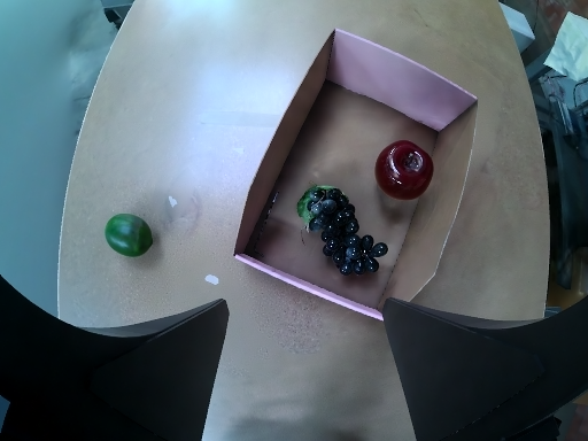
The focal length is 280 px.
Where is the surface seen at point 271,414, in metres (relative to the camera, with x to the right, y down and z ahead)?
(-0.034, 0.292, 0.356)

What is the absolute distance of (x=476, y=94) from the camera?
16.42 inches

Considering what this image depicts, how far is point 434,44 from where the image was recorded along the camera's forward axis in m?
0.427

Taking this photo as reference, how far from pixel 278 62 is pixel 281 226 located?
0.271 meters

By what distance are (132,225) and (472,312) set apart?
0.524 meters

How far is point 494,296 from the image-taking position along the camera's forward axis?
0.378 meters

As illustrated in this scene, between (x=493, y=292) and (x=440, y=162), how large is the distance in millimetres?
239

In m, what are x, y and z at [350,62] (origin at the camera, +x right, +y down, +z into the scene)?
(0.079, -0.218, 0.343)

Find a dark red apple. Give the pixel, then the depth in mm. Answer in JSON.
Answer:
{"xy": [416, 169], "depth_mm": 311}

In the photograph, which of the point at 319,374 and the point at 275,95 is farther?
the point at 275,95

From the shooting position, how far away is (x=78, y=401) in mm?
30

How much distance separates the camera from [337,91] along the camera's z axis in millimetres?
406

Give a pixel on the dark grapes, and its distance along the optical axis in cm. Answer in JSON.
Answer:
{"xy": [325, 206], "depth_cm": 32.4}

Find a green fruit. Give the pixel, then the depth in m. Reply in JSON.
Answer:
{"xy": [117, 236], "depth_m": 0.324}

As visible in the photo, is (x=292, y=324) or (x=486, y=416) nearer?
(x=486, y=416)

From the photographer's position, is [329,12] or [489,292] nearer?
[489,292]

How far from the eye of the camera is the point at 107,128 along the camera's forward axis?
400mm

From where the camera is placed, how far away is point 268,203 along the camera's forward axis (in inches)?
15.18

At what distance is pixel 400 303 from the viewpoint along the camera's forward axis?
0.349ft

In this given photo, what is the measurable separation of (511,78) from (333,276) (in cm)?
56.6
